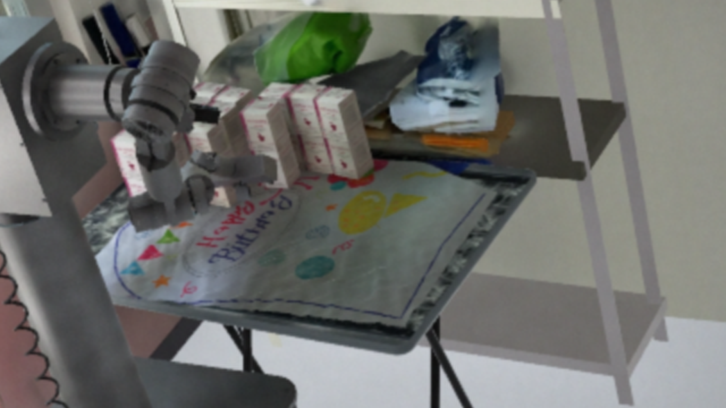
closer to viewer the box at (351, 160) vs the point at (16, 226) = the point at (16, 226)
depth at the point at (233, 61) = 3.78 metres
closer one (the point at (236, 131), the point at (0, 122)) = the point at (0, 122)
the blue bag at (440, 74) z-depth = 3.54 metres
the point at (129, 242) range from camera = 3.48 metres
